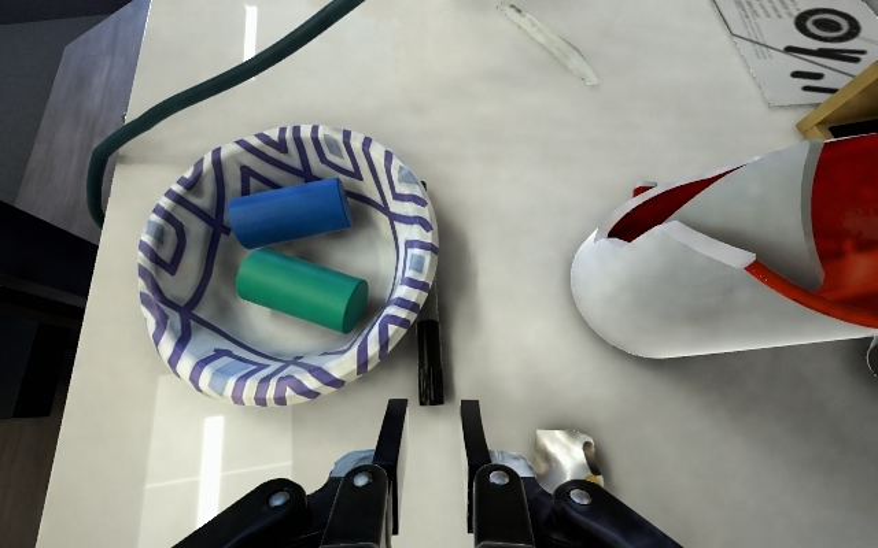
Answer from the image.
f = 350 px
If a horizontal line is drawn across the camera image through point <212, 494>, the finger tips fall above it.
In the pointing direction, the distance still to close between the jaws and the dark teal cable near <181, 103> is 9.7 cm.
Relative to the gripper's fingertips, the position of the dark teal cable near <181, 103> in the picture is higher.
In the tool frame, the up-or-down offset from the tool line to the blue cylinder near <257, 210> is 7.9 cm up.
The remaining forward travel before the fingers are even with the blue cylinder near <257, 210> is 6.6 cm.
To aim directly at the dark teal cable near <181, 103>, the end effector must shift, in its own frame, up.
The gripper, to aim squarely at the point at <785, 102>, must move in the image up.
